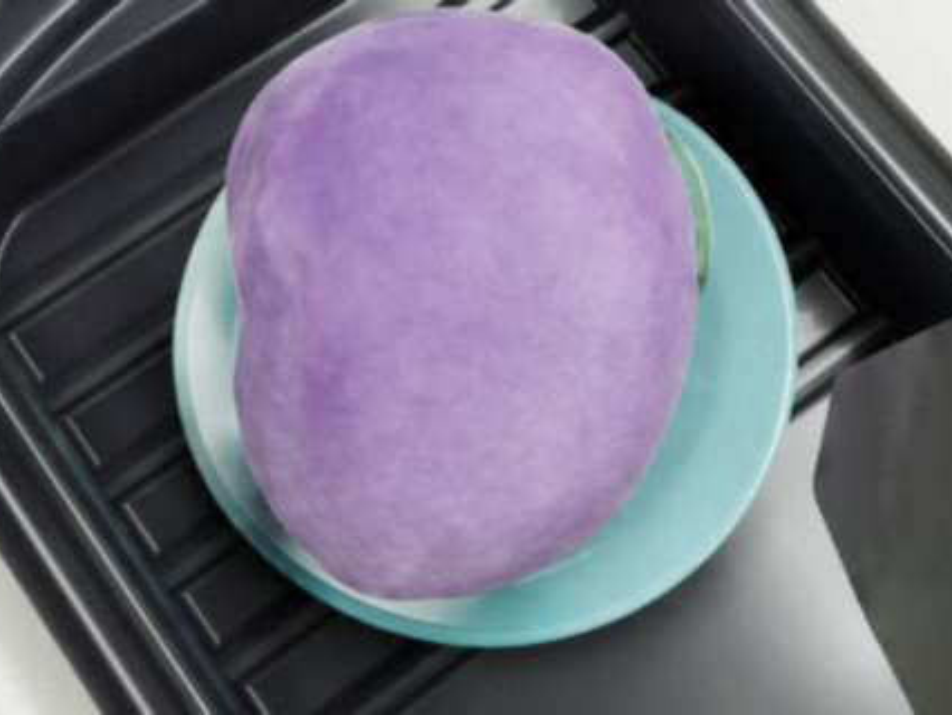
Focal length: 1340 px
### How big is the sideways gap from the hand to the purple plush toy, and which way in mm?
right: 4 mm

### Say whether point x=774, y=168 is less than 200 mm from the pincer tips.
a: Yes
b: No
a

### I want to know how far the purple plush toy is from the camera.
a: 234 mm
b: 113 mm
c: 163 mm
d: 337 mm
c

